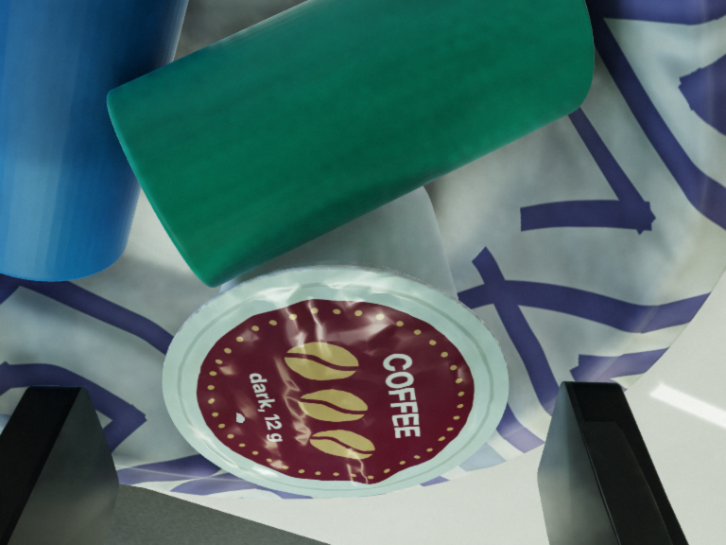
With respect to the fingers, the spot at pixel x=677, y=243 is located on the right.
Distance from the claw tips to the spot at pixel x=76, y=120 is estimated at 54 millimetres.
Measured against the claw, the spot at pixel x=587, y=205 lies right.
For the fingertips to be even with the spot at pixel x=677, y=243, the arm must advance 11 millimetres.
